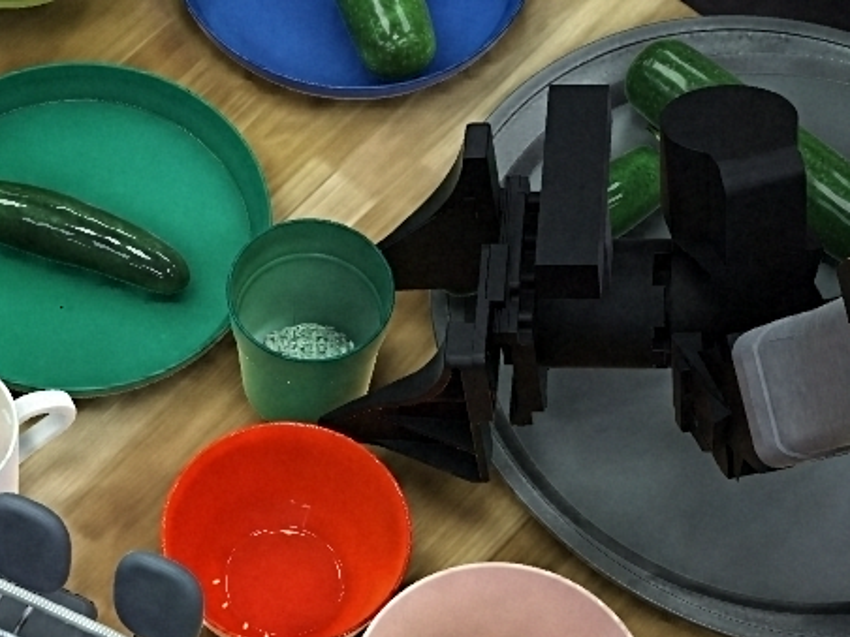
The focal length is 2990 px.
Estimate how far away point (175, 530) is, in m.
1.32
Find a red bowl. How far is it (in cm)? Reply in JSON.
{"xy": [275, 504], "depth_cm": 135.4}
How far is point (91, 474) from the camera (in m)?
1.37
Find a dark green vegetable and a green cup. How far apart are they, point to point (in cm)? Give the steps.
Dark green vegetable: at (15, 209), depth: about 140.6 cm
Green cup: at (267, 271), depth: about 136.3 cm
Gap across the image: about 12.2 cm
Depth gap = 140.6 - 136.3 = 4.3 cm
Distance = sqrt(gap across the image^2 + depth gap^2) = sqrt(12.2^2 + 4.3^2) = 12.9 cm
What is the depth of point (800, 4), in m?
2.40
